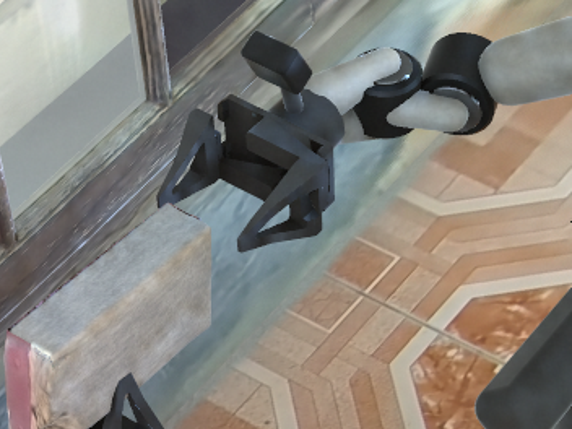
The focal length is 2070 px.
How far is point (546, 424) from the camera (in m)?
1.06
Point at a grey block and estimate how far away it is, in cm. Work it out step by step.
Position in the image: (69, 366)
Endpoints: (8, 411), (211, 246)
Span in the image = √((211 - 8)² + (411 - 246)²) = 262 px
Actual span ≈ 19.3 cm
Distance = focal length × actual span / span in the image = 2070 × 19.3 / 262 = 152.5 cm
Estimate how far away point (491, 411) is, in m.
1.07
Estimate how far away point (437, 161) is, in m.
2.27
